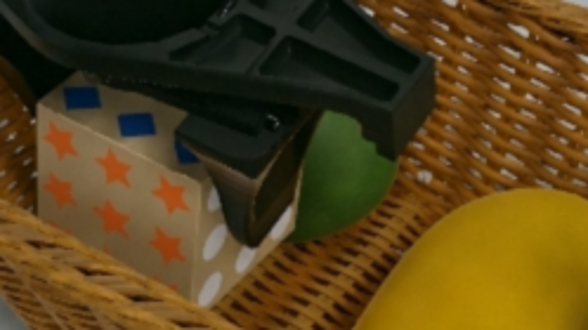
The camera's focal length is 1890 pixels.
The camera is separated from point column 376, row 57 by 45.6 centimeters.
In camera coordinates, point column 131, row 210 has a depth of 51.9 centimeters.
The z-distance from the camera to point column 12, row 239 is 49.2 centimeters.
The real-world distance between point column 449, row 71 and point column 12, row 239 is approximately 17.8 centimeters.
